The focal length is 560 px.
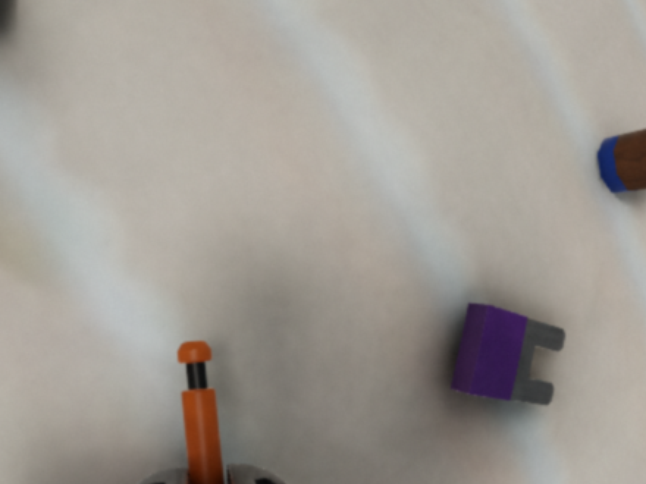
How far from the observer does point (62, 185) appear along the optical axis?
0.371 ft

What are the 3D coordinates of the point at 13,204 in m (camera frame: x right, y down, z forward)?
(-0.067, -0.009, 0.108)

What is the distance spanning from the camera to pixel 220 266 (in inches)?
5.00

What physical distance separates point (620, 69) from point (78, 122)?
19.6 centimetres

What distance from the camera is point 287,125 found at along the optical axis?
0.444 feet

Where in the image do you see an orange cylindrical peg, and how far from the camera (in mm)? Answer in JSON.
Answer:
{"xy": [209, 474], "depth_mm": 86}

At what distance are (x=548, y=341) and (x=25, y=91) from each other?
15.8cm

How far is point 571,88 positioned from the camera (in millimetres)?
180

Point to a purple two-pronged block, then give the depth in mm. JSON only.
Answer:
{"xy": [514, 335], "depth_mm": 149}

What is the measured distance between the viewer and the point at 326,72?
14.1 cm

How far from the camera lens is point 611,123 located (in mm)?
188

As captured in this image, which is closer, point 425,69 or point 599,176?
point 425,69

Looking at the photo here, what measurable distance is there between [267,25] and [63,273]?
0.080m

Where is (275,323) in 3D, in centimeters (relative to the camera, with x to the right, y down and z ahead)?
(-1.1, 1.9, 13.2)

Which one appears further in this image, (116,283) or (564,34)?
(564,34)

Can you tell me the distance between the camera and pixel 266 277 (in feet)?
0.431

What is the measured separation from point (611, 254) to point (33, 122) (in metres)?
0.186

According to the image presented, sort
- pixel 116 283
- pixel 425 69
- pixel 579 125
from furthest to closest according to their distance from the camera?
pixel 579 125, pixel 425 69, pixel 116 283

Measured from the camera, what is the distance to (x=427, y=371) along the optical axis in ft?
0.488
